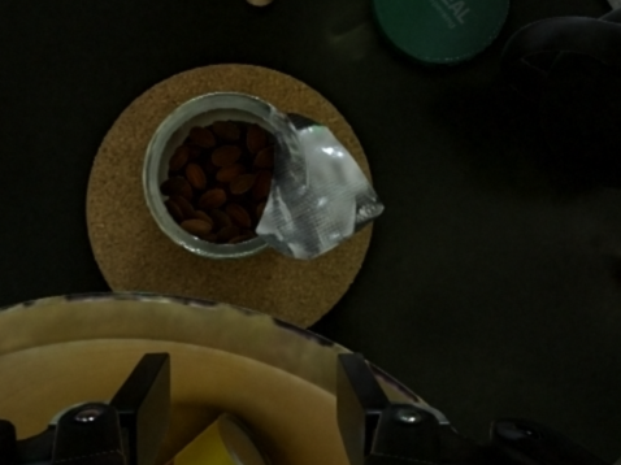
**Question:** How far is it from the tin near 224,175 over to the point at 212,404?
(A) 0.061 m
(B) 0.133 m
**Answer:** (B)

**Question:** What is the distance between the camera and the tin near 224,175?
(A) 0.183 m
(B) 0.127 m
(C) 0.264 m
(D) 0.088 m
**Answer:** (C)

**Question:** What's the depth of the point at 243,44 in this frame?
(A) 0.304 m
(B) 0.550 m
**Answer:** (A)

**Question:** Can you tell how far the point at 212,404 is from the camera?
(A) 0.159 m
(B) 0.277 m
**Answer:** (B)

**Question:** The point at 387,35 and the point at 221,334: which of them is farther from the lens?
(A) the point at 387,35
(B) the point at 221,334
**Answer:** (A)

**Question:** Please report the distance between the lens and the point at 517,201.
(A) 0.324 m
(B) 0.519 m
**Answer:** (A)

